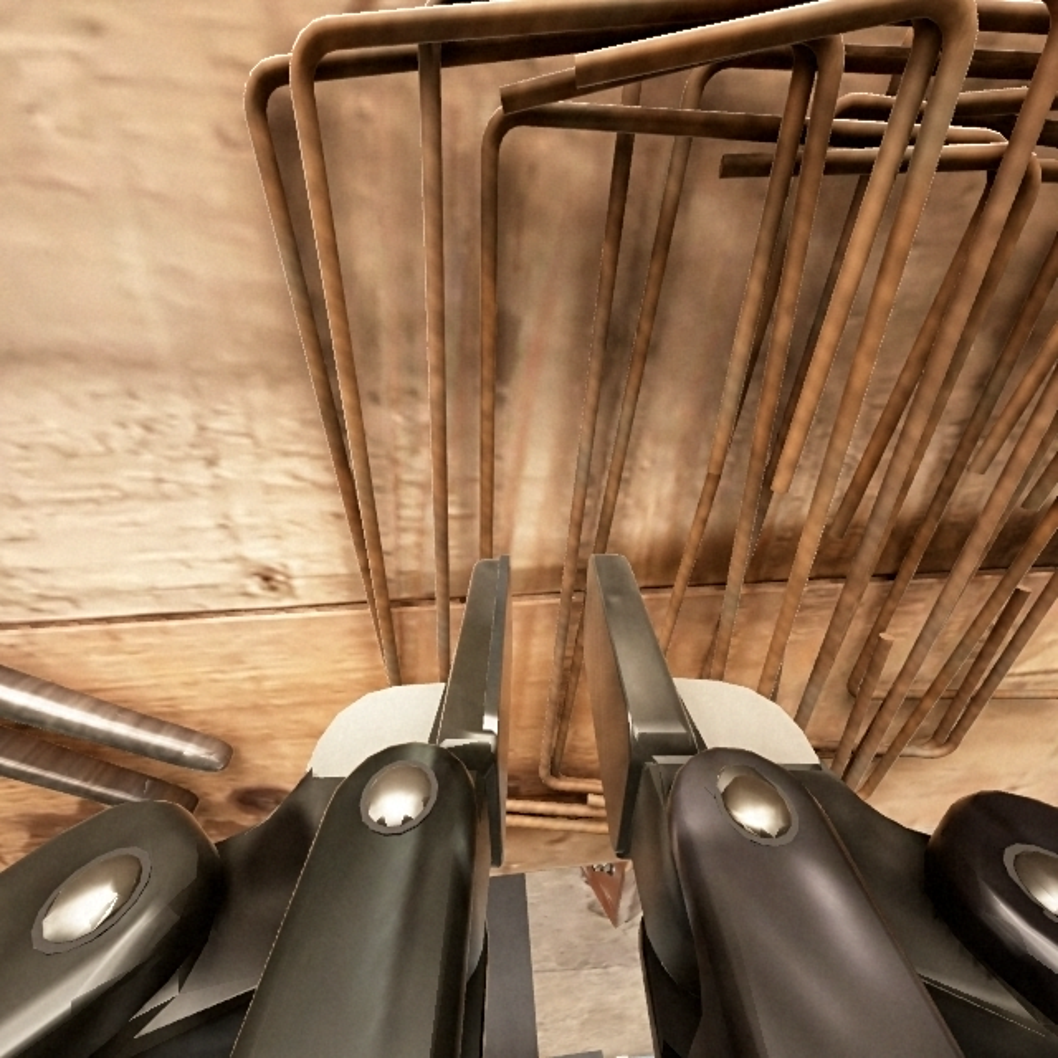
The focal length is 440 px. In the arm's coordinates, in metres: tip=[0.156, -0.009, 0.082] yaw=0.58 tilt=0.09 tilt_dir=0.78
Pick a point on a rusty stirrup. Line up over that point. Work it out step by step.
Rusty stirrup: pixel (761, 20)
Spot straight below the gripper: (525, 501)
Gap right in the image: about 0.033 m
Gap up in the image: about 0.086 m
Image right, in the arm's axes = (cos(yaw), sin(yaw)) = (cos(0.58), sin(0.58)) = (0.836, 0.548)
Image up, in the arm's axes = (-sin(yaw), cos(yaw)) = (-0.548, 0.836)
Move = gap right * image right + gap up * image up = 0.033 * (0.836, 0.548) + 0.086 * (-0.548, 0.836) = (-0.020, 0.090) m
Goal = tip + move = (0.156, -0.009) + (-0.020, 0.090) = (0.136, 0.081) m
Length of the move = sqrt((-0.020)^2 + 0.090^2) = 0.092 m
Already lined up (within 0.02 m)? 0.092 >= 0.02, so no
